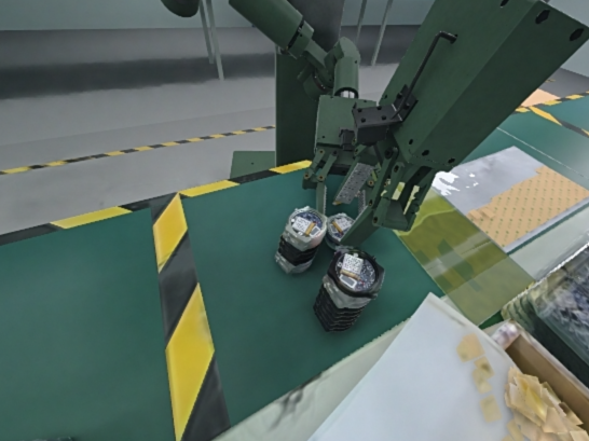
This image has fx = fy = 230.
Prompt: How far into the scene is the white paper at <401, 413>, counting from the camera?
Response: 17.0 cm

Prompt: Which is at less depth: point <30, 380> or the tan scraps at <553, 438>?
Response: the tan scraps at <553, 438>

Prompt: From the camera's point of view, which is nearer: point <577, 119> or point <318, 403>?
Response: point <318, 403>

Prompt: Please compare point <172, 325> and point <542, 437> and say which is nearer to the camera.
Response: point <542, 437>

Prompt: What's the camera depth reading for point <571, 419>?
Response: 18.2 cm

Prompt: What's the distance from my viewpoint to point <14, 263>?
Response: 28.3 cm

Prompt: distance from the white paper at <401, 413> to the tan scraps at <553, 438>?
Response: 11.9 cm

Prompt: In three-dimensional space, how far apart are point <542, 437> and point <14, 263>?
Response: 52.6 cm

